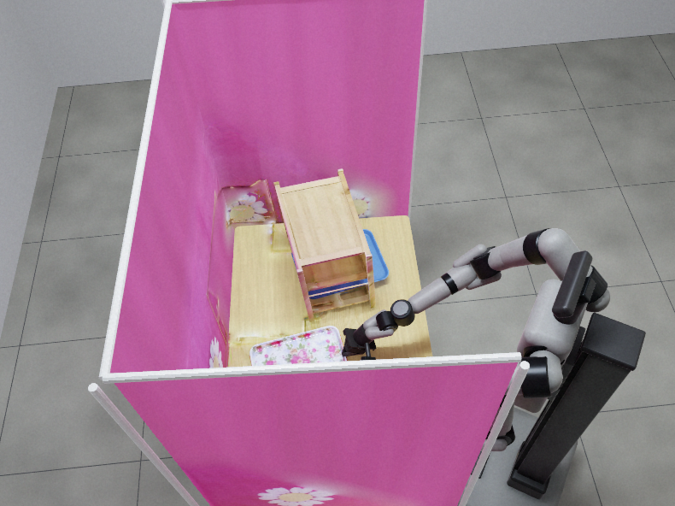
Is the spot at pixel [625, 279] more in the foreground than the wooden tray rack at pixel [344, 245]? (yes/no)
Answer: no
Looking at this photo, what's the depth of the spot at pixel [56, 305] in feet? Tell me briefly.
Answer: Close to 10.1 feet.
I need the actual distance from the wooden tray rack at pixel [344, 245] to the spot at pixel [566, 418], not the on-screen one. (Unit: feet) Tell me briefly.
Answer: Around 2.6 feet, point to point.
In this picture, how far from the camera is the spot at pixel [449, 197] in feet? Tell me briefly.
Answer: It's 11.1 feet away.
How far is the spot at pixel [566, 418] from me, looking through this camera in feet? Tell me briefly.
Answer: Looks like 5.9 feet.
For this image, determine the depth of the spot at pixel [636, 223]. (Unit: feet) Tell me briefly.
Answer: The camera is 10.6 feet from the spot at pixel [636, 223].
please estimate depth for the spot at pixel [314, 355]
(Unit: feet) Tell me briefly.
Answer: 6.6 feet from the camera.
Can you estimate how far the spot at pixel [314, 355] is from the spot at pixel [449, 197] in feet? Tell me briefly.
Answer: My estimate is 5.3 feet.
